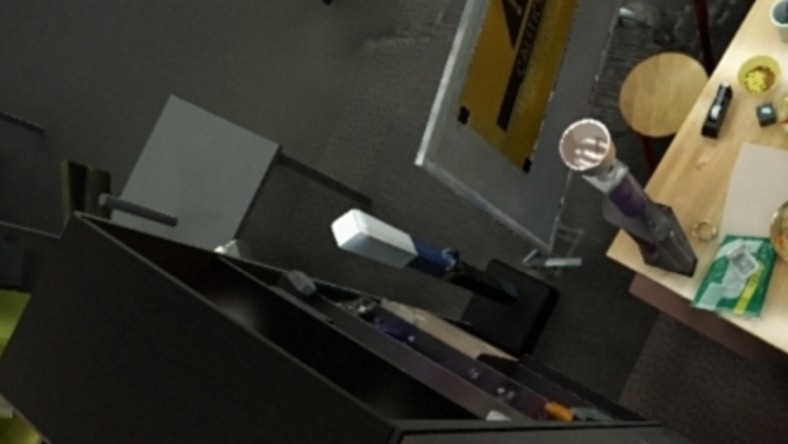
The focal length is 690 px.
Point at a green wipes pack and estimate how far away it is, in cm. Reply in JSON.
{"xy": [731, 292], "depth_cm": 194.8}
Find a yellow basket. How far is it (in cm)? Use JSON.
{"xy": [785, 111], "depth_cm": 201.0}
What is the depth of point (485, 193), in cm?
241.9
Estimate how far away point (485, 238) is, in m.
3.449
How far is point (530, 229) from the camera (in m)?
2.821
